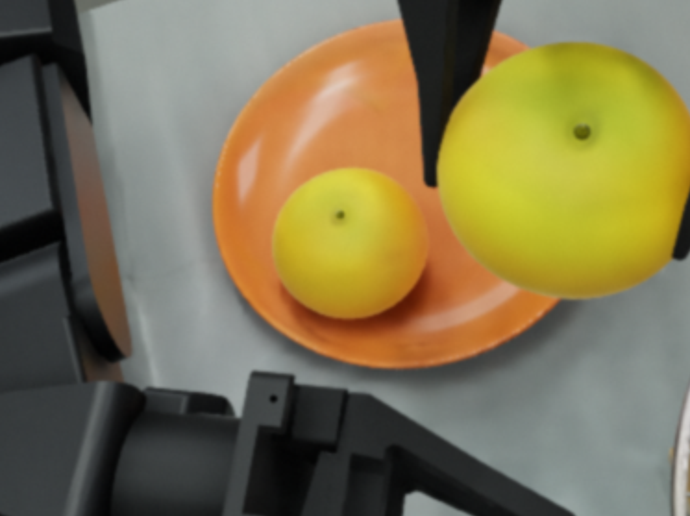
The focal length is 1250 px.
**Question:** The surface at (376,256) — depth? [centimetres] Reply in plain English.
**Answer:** Roughly 58.0 centimetres.

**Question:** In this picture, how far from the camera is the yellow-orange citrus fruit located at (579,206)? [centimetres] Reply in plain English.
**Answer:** Around 33.1 centimetres.

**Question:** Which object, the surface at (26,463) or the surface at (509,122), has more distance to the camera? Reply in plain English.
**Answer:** Farther: the surface at (26,463)

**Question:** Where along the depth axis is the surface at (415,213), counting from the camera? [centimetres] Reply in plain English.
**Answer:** I'd estimate 59.6 centimetres.

